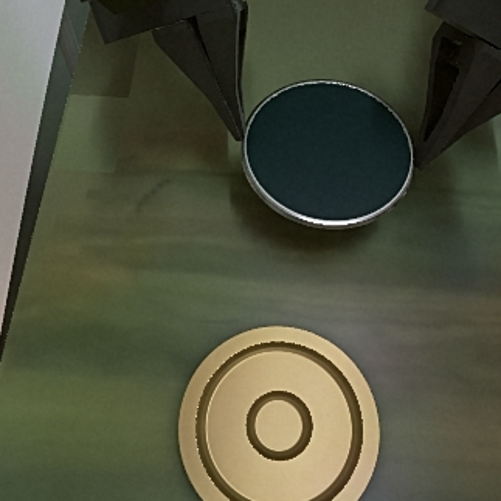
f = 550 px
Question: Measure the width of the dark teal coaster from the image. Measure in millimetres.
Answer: It measures about 104 millimetres.

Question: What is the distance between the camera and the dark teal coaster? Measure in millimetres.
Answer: Roughly 327 millimetres.

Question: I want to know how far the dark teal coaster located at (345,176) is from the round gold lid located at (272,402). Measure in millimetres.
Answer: Close to 138 millimetres.

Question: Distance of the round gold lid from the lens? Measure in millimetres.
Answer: 315 millimetres from the camera.

